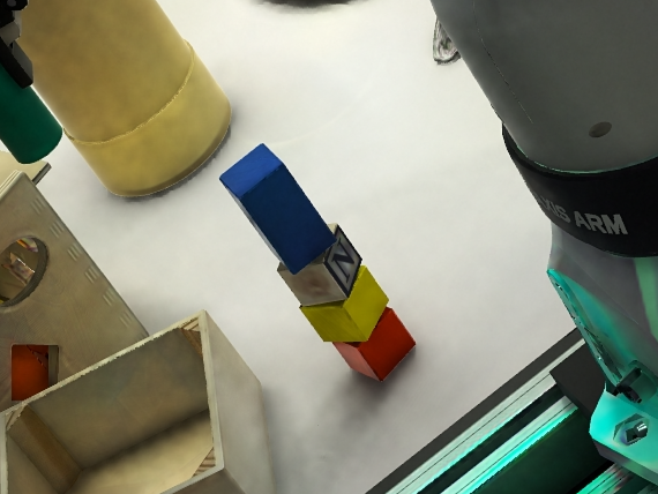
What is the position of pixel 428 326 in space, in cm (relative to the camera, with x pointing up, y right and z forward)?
(-4.2, 5.3, 154.5)

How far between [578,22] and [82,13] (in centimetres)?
69.5

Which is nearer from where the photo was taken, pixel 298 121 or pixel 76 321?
pixel 76 321

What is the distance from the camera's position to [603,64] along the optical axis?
1047mm

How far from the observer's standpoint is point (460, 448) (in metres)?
1.25

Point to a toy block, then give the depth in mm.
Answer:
(344, 264), 1499 mm

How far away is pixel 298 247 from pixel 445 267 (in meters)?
0.12

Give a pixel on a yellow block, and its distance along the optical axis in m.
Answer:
(339, 317), 1.505 m

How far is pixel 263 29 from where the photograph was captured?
1842 mm

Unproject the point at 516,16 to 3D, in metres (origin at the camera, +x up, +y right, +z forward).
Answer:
(0.083, 0.068, 1.042)

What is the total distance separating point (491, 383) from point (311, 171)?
0.26 meters

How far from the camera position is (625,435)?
117.6cm

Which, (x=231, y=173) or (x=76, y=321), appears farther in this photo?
(x=76, y=321)

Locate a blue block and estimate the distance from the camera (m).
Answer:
[289, 244], 1.476 m

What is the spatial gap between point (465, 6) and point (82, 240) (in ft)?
2.46

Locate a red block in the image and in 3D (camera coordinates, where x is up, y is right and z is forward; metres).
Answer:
(388, 334), at (-0.046, 0.031, 1.525)

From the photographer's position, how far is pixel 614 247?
43.11 inches

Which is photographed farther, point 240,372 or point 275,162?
point 240,372

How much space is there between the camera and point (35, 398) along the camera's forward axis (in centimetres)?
156.7

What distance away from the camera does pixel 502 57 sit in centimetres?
105.7

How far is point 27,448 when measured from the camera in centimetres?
157.0
